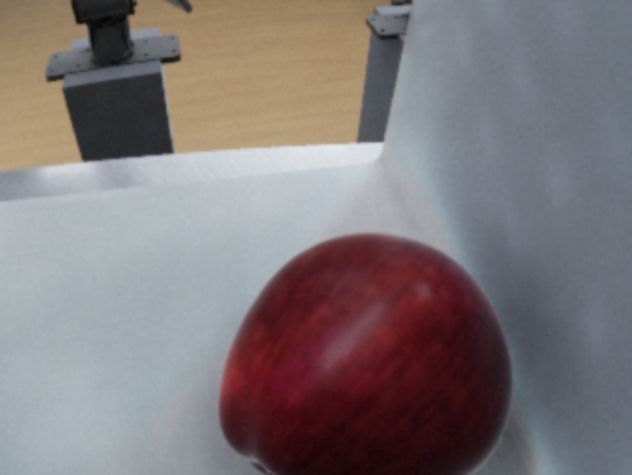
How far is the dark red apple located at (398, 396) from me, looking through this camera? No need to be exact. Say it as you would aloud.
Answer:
ten centimetres
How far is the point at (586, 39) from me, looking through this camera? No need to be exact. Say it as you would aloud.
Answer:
ten centimetres
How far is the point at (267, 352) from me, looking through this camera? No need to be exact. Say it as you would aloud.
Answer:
eleven centimetres
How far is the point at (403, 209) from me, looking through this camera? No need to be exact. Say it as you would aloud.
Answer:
twenty-two centimetres
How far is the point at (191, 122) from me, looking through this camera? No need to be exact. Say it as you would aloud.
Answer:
two hundred centimetres
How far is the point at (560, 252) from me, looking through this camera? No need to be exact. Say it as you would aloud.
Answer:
twelve centimetres
